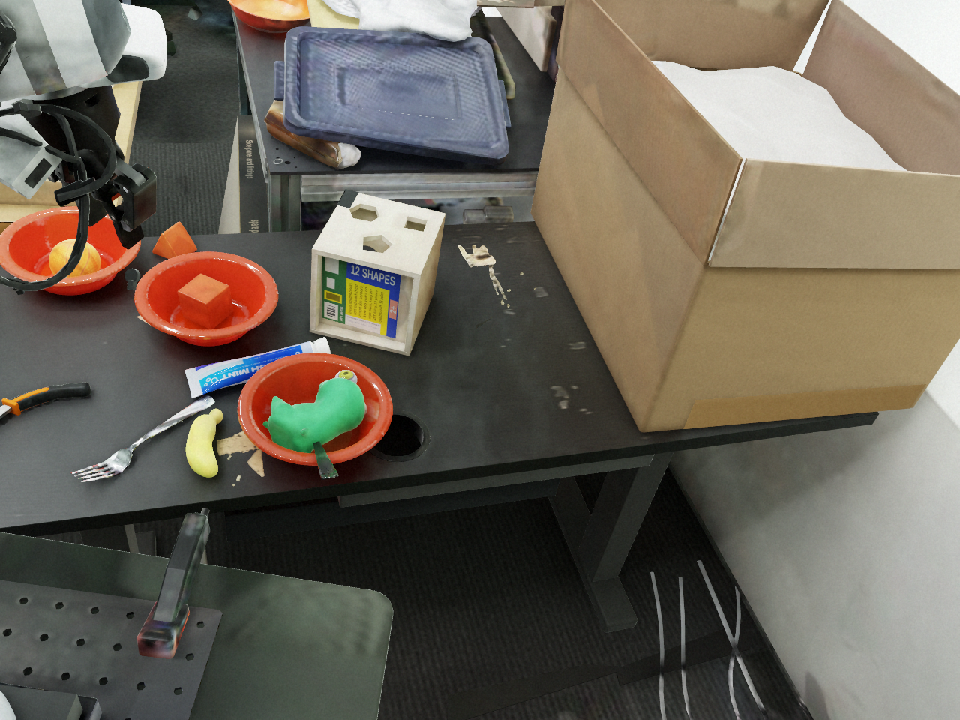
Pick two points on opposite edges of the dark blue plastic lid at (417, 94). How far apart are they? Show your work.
True size ~ 38.0 cm
Edges: (273, 81), (506, 103)
Apparent size = sqrt((506 - 273)**2 + (103 - 81)**2) = 234 px
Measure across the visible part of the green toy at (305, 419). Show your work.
True size ~ 11.3 cm
Edges: (270, 433), (363, 397)
Apparent size = sqrt((363 - 270)**2 + (433 - 397)**2) = 100 px
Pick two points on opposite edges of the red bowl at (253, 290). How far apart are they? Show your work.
True size ~ 17.6 cm
Edges: (134, 298), (278, 298)
Apparent size = 278 - 134 = 144 px
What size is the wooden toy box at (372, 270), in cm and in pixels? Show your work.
True size ~ 19.7 cm
Edges: (355, 342), (389, 200)
Apparent size = sqrt((389 - 355)**2 + (342 - 200)**2) = 146 px
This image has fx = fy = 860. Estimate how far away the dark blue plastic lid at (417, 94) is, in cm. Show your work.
Distance from the camera = focal length * true size / apparent size = 860 * 38.0 / 234 = 139.7 cm
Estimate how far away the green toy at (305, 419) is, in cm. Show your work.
Distance from the camera = focal length * true size / apparent size = 860 * 11.3 / 100 = 97.2 cm
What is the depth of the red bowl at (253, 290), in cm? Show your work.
Distance from the camera = focal length * true size / apparent size = 860 * 17.6 / 144 = 105.1 cm
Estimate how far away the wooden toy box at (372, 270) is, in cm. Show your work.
Distance from the camera = focal length * true size / apparent size = 860 * 19.7 / 146 = 116.0 cm
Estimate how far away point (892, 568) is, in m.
1.369
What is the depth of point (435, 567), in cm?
176.7
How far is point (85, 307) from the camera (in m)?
1.132
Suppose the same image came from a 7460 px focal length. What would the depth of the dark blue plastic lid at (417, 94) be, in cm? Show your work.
Distance from the camera = focal length * true size / apparent size = 7460 * 38.0 / 234 = 1211.5 cm
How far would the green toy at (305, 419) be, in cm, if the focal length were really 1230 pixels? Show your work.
Distance from the camera = focal length * true size / apparent size = 1230 * 11.3 / 100 = 139.0 cm
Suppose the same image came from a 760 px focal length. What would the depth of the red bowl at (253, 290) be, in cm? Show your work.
Distance from the camera = focal length * true size / apparent size = 760 * 17.6 / 144 = 92.9 cm
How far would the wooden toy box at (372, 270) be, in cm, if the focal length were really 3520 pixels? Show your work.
Distance from the camera = focal length * true size / apparent size = 3520 * 19.7 / 146 = 475.0 cm
